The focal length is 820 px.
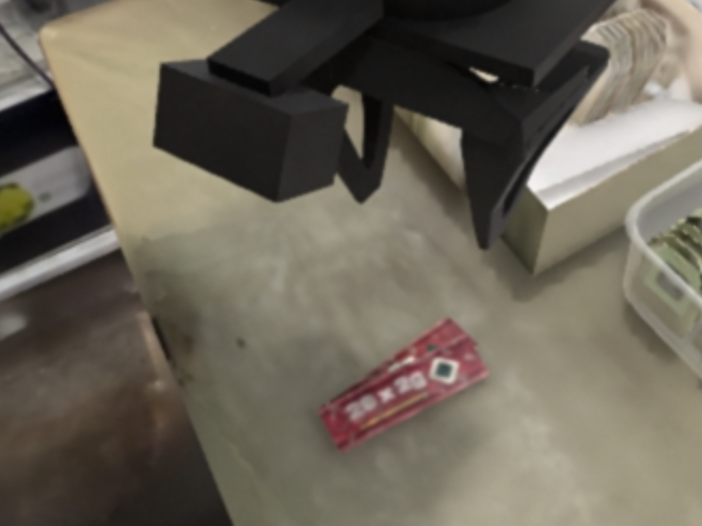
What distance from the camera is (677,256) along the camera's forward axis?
38.9cm

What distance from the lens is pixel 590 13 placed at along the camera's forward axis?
236 millimetres

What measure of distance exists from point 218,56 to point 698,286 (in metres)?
0.27

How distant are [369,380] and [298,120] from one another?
25.4cm

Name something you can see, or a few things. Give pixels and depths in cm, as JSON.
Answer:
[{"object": "red stick packet", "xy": [462, 371], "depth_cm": 42.2}]

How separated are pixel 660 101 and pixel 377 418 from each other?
0.882ft

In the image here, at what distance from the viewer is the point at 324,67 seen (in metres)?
0.28

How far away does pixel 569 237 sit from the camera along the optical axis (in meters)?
0.44

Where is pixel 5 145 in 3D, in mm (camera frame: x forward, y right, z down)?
(919, -387, -131)

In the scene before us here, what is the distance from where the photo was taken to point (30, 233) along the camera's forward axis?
3.405 ft

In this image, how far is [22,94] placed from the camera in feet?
2.95

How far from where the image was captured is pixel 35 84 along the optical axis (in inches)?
35.69

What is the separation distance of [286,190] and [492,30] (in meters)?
0.08

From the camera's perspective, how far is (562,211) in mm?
411

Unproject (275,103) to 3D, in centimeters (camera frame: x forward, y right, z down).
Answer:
(19.3, -1.8, -3.7)
